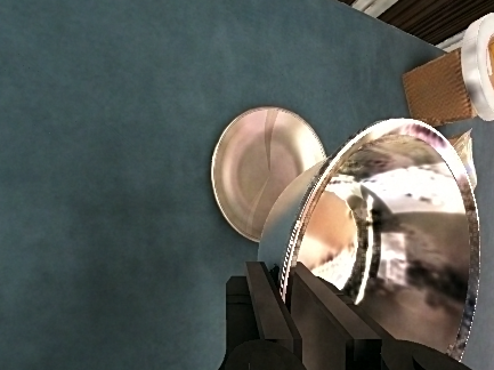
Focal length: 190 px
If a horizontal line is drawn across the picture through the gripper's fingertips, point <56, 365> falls below it.
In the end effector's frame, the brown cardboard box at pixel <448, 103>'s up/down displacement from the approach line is 5.7 inches up.
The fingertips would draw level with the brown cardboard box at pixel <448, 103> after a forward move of 7.3 inches.
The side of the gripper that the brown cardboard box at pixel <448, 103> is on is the right.
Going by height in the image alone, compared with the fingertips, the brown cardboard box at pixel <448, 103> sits higher.
